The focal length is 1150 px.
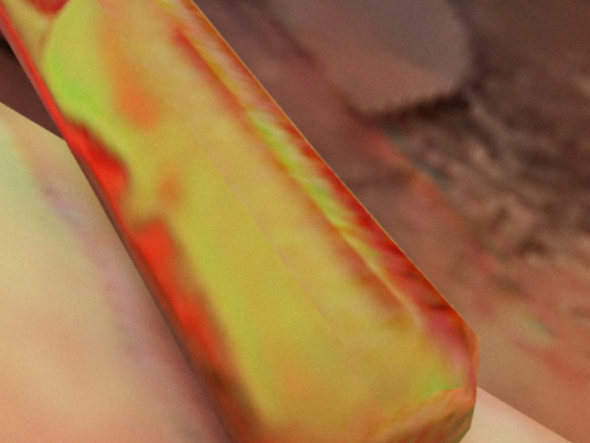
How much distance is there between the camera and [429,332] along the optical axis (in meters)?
0.124

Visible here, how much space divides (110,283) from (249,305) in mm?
37

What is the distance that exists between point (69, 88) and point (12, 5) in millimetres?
26

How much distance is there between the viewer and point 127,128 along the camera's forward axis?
0.506ft

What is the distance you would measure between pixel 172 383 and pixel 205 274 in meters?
0.024

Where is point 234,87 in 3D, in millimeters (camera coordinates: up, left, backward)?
(18, 8, -155)

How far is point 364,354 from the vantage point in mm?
121

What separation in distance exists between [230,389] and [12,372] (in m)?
0.037

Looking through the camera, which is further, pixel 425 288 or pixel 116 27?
pixel 116 27

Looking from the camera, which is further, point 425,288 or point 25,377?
point 25,377

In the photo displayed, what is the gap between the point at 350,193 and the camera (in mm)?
143

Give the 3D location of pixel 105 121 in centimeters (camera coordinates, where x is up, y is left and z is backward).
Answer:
(1.4, 2.6, -15.8)

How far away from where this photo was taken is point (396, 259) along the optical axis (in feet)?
0.436

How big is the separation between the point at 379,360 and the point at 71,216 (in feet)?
0.206

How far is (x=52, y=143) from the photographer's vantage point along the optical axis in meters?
0.173

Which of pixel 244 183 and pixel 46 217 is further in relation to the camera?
pixel 46 217

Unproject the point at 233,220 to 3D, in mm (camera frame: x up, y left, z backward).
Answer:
(0, 7, -137)

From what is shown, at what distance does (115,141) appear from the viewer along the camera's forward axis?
0.156 meters

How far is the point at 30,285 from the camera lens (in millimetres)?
159

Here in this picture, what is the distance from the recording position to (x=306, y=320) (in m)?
0.125
